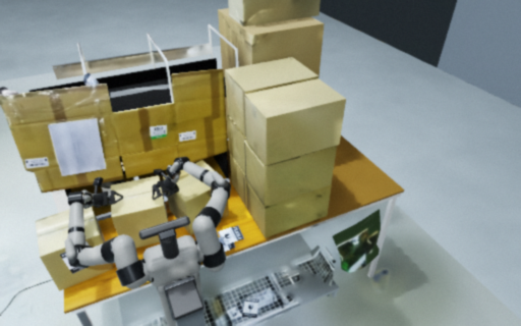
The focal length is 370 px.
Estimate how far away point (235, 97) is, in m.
1.859
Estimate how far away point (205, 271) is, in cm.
278.1
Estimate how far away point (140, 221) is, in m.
1.869
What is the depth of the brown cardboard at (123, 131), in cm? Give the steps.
Actual span ≈ 100.9 cm
Opposite edges: (16, 145), (225, 118)
Span in pixels = √((225 − 16)² + (145 − 118)²) = 211 px
Distance from the camera = focal length × actual span / span in pixels = 370 × 100.9 / 211 = 176.9 cm
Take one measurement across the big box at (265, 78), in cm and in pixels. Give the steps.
Actual span ≈ 46.2 cm
Opposite edges: (227, 110), (292, 57)
Span in pixels = √((292 − 227)² + (110 − 57)²) = 84 px
